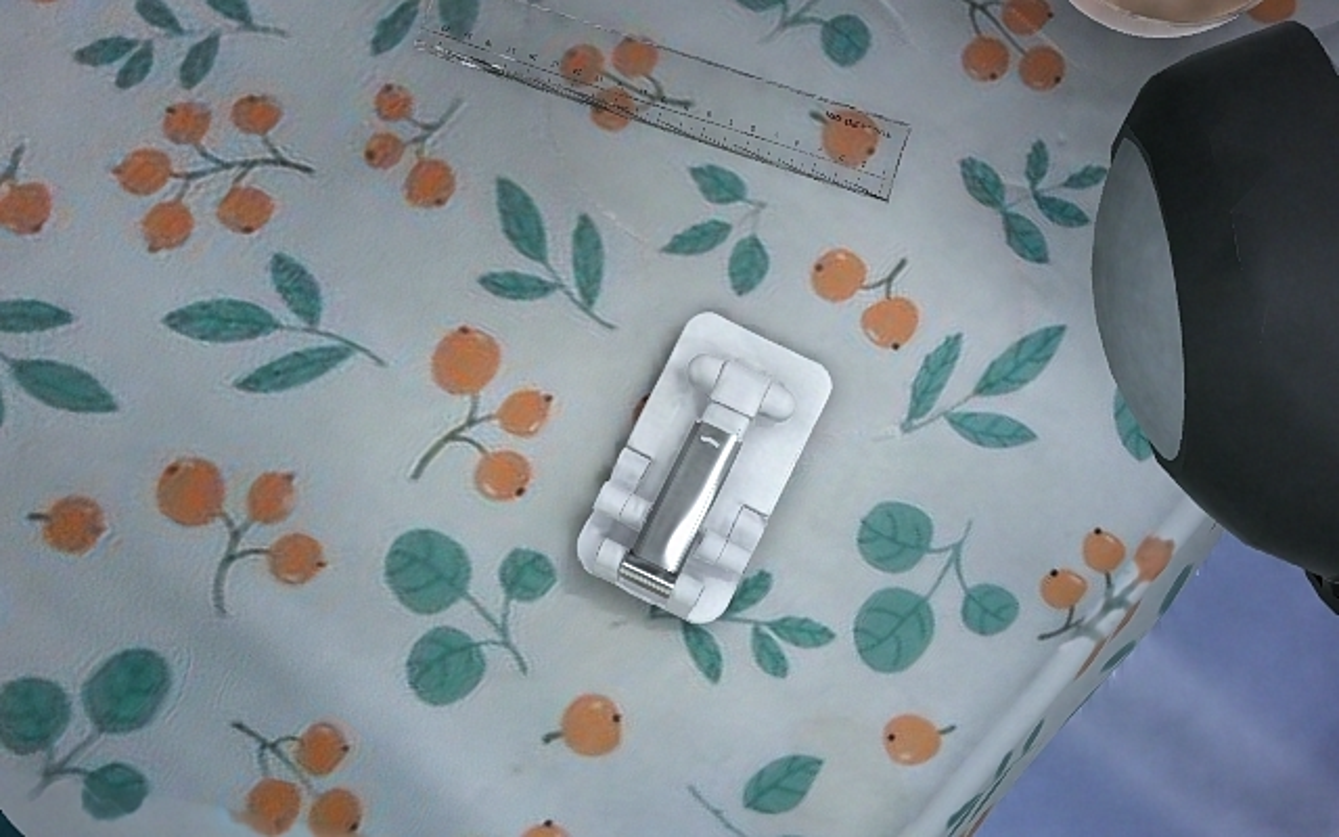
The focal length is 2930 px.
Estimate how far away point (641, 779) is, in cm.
115.8
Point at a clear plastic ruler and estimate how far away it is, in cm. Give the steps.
Position in the image: (701, 111)
Endpoints: (427, 12), (899, 164)
Apparent size = √((899 − 427)² + (164 − 12)²) = 496 px
Real size ≈ 21.2 cm
Depth = focal length × real size ÷ apparent size = 2930 × 21.2 ÷ 496 = 125.2 cm
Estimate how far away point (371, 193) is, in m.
1.230
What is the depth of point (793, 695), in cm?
117.2
